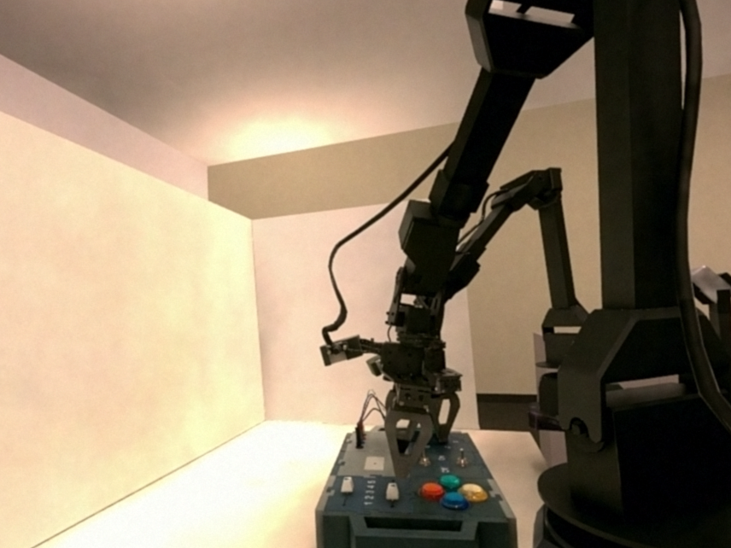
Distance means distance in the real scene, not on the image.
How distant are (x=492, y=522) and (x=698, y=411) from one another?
266 millimetres

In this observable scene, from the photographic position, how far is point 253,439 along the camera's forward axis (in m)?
0.994

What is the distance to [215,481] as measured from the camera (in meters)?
0.733

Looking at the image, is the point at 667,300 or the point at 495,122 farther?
the point at 495,122

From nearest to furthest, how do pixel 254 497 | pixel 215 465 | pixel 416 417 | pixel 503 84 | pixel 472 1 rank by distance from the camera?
pixel 472 1
pixel 503 84
pixel 416 417
pixel 254 497
pixel 215 465

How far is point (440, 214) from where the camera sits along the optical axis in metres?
0.419

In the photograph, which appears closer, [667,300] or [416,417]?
[667,300]

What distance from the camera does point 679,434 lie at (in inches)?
8.90

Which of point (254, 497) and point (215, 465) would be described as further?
point (215, 465)

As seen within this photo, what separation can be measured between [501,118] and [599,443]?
0.269m

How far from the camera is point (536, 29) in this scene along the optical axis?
31.5cm

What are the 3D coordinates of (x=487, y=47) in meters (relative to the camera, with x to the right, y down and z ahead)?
(0.089, -0.167, 0.315)

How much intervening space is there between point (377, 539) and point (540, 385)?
1.626 feet

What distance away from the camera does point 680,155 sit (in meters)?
0.232

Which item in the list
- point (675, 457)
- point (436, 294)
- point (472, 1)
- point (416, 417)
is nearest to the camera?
point (675, 457)

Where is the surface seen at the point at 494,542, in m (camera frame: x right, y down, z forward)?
(0.134, 0.282, 0.416)

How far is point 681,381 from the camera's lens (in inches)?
10.61

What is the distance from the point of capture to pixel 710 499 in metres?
0.228

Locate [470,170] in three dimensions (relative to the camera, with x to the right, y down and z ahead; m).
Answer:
(0.098, -0.097, 0.394)

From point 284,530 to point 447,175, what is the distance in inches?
20.87

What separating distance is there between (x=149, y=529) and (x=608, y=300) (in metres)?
0.673

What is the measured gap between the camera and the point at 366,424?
3.615 ft

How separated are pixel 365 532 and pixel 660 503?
0.914 ft
